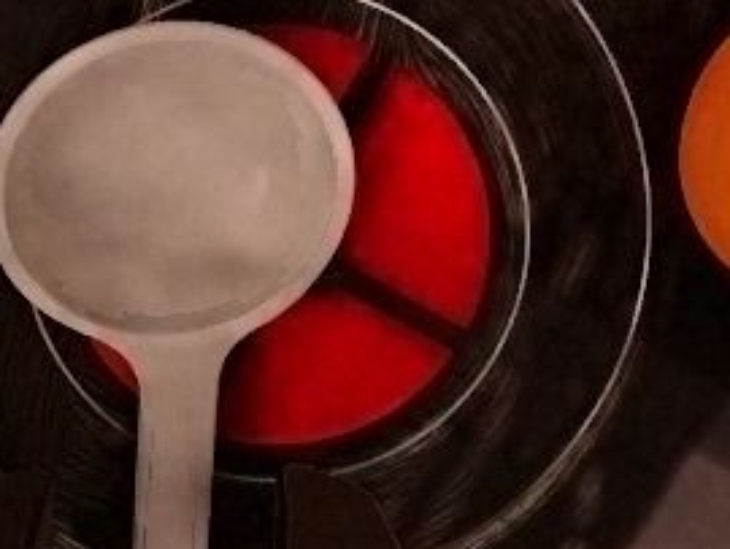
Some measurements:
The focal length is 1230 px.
Question: Roughly how far is pixel (425,274) from the grey ladle spoon at (101,217) in the actual scene (millimeters)?
Answer: 39 millimetres.

Question: Depth reading at the grey ladle spoon at (101,217) (millimeters)?
Answer: 138 millimetres.

Question: Measure pixel (393,39) to pixel (233,12), straight line. Answer in millimeters.
Answer: 19 millimetres.

